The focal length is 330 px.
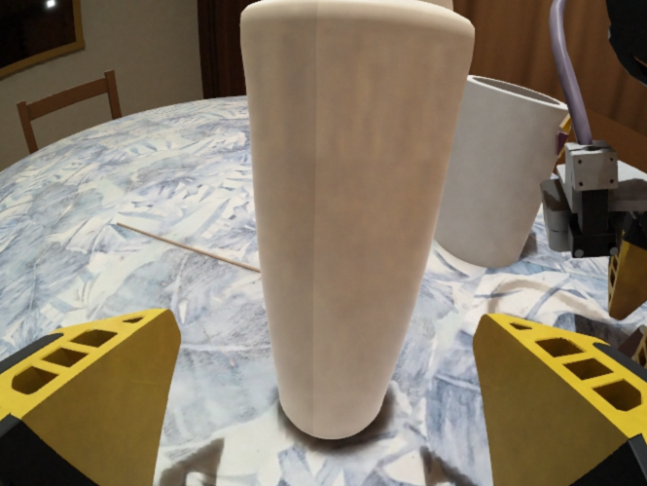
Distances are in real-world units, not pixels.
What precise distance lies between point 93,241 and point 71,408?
0.306 metres

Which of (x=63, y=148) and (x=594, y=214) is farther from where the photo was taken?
(x=63, y=148)

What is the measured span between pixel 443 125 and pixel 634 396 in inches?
2.82

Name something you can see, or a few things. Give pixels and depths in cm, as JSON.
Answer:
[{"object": "cream bottle", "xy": [337, 139], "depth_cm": 6.2}, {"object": "chair", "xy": [109, 80], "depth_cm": 93.6}]

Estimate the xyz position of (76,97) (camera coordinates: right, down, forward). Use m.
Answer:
(-0.879, -0.525, 0.874)

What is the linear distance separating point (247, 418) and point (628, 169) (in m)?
0.240

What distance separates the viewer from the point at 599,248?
0.108 m

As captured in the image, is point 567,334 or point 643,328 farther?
point 643,328

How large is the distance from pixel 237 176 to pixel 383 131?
1.189ft

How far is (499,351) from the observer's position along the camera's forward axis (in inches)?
3.08

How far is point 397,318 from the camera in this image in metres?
0.099

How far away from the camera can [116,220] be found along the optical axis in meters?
0.318

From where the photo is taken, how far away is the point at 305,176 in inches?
2.72

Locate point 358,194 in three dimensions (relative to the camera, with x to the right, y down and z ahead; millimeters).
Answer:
(7, -10, 69)

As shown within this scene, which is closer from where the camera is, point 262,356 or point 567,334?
point 567,334

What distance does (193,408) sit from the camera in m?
0.162

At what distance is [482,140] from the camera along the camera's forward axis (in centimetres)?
21.7

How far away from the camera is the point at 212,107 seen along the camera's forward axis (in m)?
0.716
